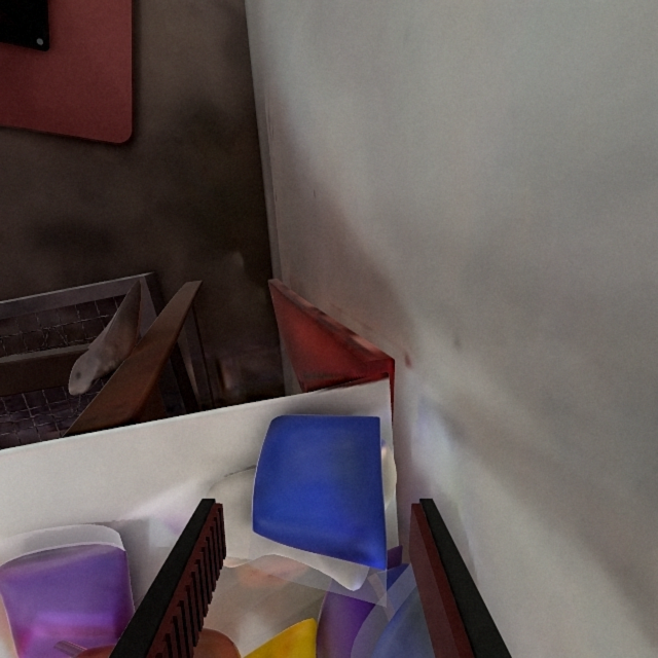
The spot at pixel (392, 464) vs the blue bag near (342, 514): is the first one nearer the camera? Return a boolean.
False
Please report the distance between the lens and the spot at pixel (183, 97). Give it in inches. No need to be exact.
Roughly 31 in
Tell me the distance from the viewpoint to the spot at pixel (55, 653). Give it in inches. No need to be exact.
Roughly 6 in
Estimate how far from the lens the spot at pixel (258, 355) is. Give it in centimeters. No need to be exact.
Roughly 95 cm
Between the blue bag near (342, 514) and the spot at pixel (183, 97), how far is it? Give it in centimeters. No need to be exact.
Roughly 91 cm
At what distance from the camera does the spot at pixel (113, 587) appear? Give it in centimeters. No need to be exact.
Roughly 15 cm
